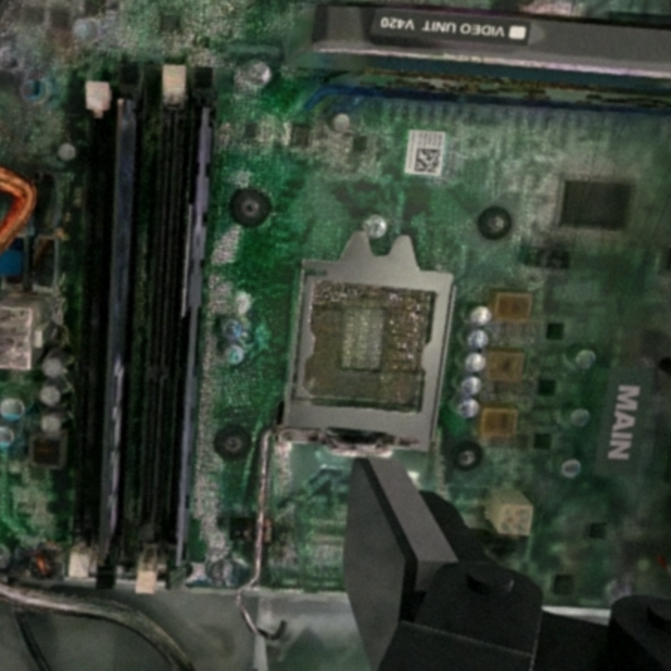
Could you tell me how far to the left or right the orange power wires @ x=20, y=215 is from the fingers? Use centimetres. Reply in plain English.

4.5 cm left to line up with the orange power wires @ x=20, y=215.

What is the lateral distance, with direction, from the gripper tips to the dark memory module @ x=202, y=191? Use centimetres. Tell me briefly.

About 0.5 cm right, I think.

In the left-right direction, how far is the memory module @ x=124, y=208 from the fingers? Use centimetres. Tell me briefly.

1.7 cm left, roughly.

Looking at this frame, should the TCP go left to align with pixel x=622, y=288?

No

Tell me whether the jaws would still fall short of the orange power wires @ x=20, y=215 once pushed 7 cm along their axis.

Yes

How much more forward travel do the fingers need to be level with the memory module @ x=124, y=208? Use centimetres. Tell me briefly.

13.1 cm or so.

